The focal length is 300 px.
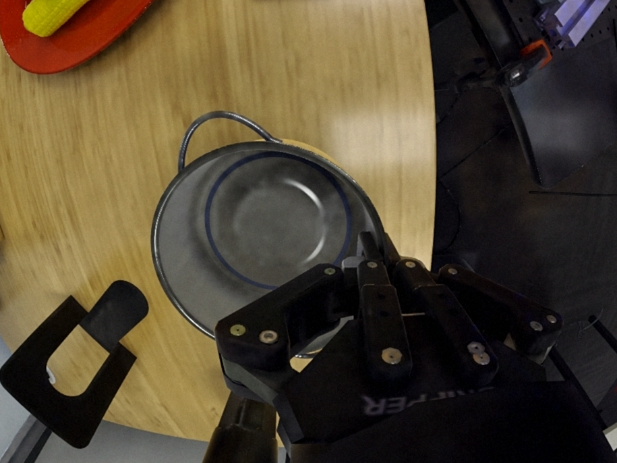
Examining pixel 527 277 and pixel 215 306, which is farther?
pixel 527 277

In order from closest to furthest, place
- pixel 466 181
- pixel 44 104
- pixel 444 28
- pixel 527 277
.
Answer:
pixel 44 104
pixel 444 28
pixel 466 181
pixel 527 277

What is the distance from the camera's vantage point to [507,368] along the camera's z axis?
6.9 centimetres

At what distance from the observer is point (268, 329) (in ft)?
0.28

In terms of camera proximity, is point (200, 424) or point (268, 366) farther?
point (200, 424)

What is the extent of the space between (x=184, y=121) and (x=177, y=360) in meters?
0.27

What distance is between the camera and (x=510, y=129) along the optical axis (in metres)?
0.95

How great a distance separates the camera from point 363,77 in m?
0.20

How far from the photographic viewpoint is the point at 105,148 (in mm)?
224

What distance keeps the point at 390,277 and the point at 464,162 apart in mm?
1075

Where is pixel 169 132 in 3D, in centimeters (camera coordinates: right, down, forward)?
(-11.3, -8.1, 22.0)

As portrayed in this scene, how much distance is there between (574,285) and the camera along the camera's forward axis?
1.22 metres

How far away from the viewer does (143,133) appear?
0.22 metres

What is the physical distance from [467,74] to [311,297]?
393 millimetres

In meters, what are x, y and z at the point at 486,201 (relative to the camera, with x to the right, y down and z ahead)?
(0.715, -0.123, 1.071)

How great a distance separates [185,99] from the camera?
209mm

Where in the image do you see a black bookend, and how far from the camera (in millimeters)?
(71, 422), 196 millimeters

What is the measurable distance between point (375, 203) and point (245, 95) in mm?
132
